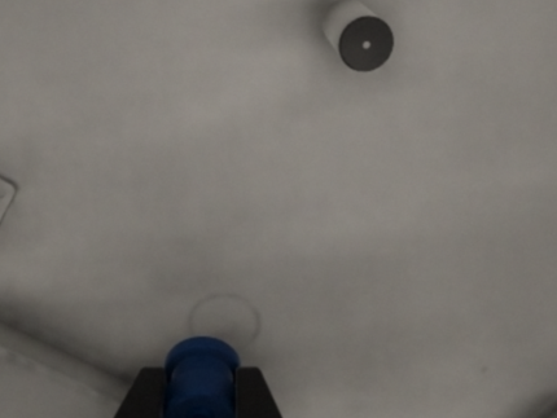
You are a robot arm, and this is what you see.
the surface at column 169, row 198 distance from the surface at column 454, row 174:
5 centimetres.
the surface at column 31, row 307 depth (from camera):
13 centimetres.
range to the surface at column 454, row 174:
13 centimetres.
the surface at column 9, row 146 depth value:
12 centimetres.
more distant of the surface at column 284, row 360 / the surface at column 175, row 364:
The surface at column 284, row 360.
the surface at column 66, row 306 z-depth:
13 centimetres.
